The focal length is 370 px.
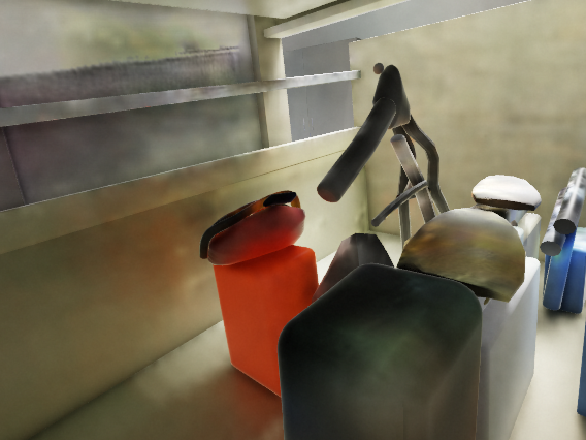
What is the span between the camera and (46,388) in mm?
280

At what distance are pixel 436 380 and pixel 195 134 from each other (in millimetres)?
322

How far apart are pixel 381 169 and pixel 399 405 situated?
0.48 meters

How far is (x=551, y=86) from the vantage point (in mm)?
404

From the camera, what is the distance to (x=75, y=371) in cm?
29.5

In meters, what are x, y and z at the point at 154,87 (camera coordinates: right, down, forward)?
(-0.133, -0.127, 0.334)

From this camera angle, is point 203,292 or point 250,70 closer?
point 203,292

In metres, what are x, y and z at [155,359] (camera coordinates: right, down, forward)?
(-0.131, 0.131, 0.349)

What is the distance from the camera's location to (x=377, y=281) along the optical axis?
17.5 centimetres

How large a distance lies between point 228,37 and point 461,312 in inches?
14.26

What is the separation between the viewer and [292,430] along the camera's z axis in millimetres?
160

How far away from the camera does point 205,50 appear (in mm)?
369

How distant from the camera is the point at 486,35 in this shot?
0.42m

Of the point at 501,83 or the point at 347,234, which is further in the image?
the point at 347,234

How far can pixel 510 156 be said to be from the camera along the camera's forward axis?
45.1 centimetres

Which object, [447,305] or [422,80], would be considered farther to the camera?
[422,80]

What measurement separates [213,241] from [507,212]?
0.22m
